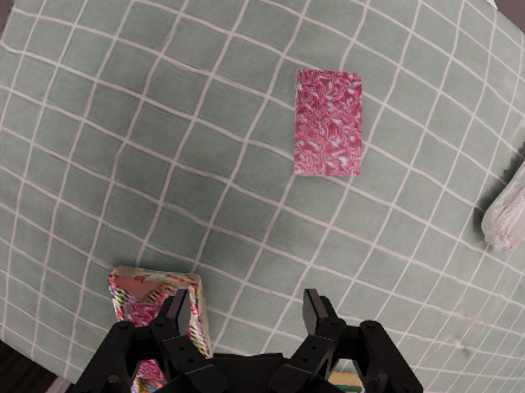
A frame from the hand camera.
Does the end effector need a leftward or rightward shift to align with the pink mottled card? right
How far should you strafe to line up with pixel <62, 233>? left: 17.4 cm
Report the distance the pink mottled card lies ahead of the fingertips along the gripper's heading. 7.0 cm
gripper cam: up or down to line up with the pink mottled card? up
